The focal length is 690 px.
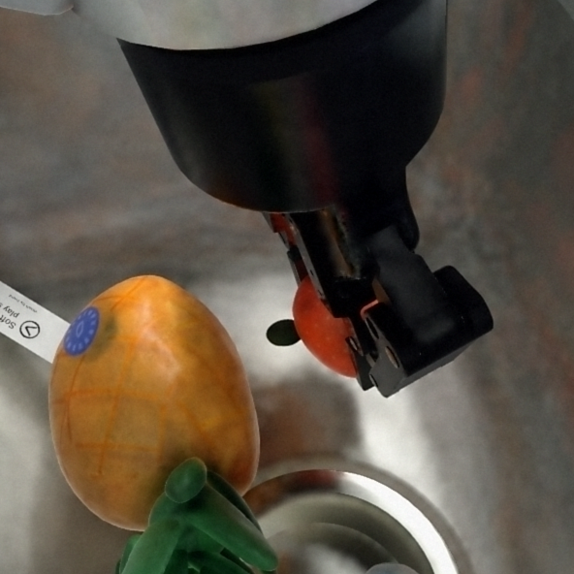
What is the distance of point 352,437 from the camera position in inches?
12.12

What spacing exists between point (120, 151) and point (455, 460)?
0.688 ft

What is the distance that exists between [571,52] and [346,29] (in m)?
0.16

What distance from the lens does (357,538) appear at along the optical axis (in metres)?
0.32

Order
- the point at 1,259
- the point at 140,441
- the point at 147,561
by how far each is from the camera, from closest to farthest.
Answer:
the point at 147,561
the point at 140,441
the point at 1,259

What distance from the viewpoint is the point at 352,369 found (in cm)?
26.8

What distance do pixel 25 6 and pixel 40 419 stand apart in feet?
0.73

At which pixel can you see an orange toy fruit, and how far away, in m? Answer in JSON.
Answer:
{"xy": [179, 483], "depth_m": 0.201}

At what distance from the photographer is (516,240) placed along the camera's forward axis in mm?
328

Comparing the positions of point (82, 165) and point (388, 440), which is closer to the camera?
point (388, 440)

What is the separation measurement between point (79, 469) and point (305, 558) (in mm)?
126

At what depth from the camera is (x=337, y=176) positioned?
0.16 meters

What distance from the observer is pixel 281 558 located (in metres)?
0.31

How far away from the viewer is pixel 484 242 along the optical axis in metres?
0.35

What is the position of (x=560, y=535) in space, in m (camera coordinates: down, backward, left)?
(0.096, -0.267, -0.106)

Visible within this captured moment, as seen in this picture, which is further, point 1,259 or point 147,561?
point 1,259

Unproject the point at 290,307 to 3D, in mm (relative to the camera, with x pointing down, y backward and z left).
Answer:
(11, -352, -2)

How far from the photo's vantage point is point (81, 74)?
0.29 meters
